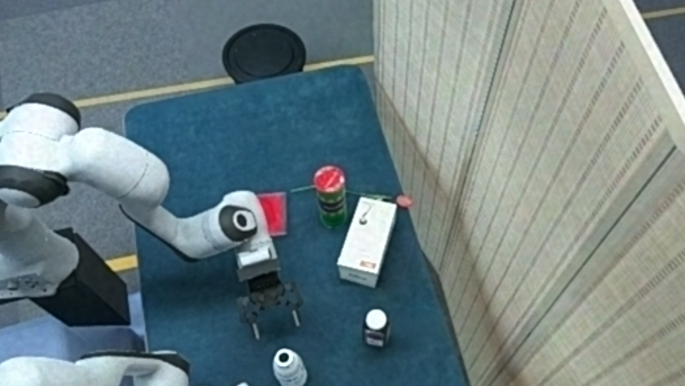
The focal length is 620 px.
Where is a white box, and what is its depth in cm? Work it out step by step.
Location: (360, 250)
Edges: (354, 281), (378, 201)
Size in the image = sqrt((378 - 354)^2 + (281 - 201)^2) = 84 px
Actual size: about 21.9 cm
Depth = focal length * actual size / size in the image = 620 * 21.9 / 84 = 161.6 cm
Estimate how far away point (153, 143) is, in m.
1.791
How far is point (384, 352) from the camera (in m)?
1.557
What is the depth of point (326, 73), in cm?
195.8
